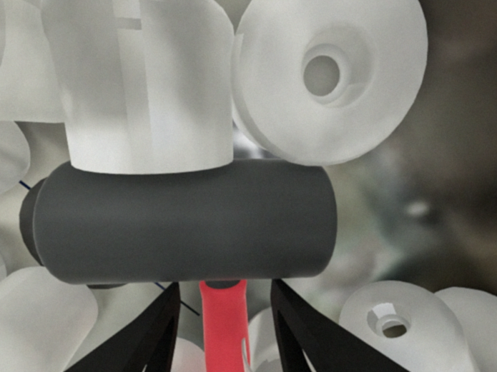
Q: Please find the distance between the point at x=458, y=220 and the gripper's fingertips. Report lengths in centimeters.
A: 12.4 cm.
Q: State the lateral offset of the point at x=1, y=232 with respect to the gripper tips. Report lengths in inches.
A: Estimate: 4.9 in left.
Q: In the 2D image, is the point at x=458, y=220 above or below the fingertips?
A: The point at x=458, y=220 appears above the fingertips in the 2D image.
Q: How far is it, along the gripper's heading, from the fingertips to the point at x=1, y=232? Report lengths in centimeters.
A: The point at x=1, y=232 is 3.1 cm ahead.
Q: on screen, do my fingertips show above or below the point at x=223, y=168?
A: The fingertips appear below the point at x=223, y=168 in the image.
